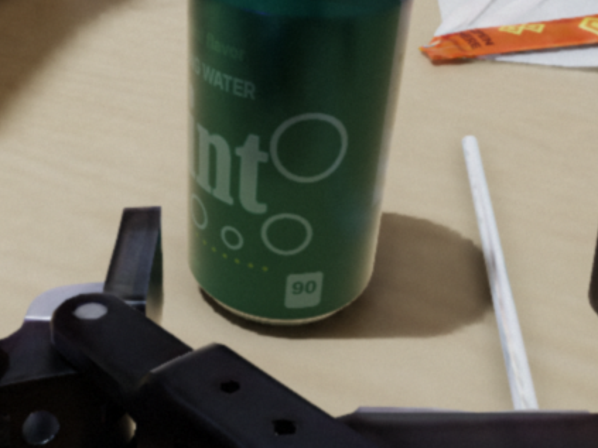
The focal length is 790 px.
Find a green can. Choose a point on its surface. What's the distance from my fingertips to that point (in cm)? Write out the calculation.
Where the fingertips would meet: pixel (364, 226), depth ≈ 17.2 cm
Green can: pixel (284, 115), depth ≈ 18.7 cm
Forward = object depth − fingertip depth = 18.7 − 17.2 = 1.5 cm
Right of the fingertips ≈ -1.6 cm
Down from the fingertips ≈ -2.4 cm
Total distance = √(forward² + right² + down²) = √(1.5² + (-1.6)² + (-2.4)²) = 3.3 cm
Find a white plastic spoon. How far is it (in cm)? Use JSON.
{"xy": [451, 26], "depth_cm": 41.2}
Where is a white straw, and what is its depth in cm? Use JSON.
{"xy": [472, 154], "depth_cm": 29.8}
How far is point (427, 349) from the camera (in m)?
0.220
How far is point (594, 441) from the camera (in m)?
0.092
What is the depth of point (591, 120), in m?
0.335
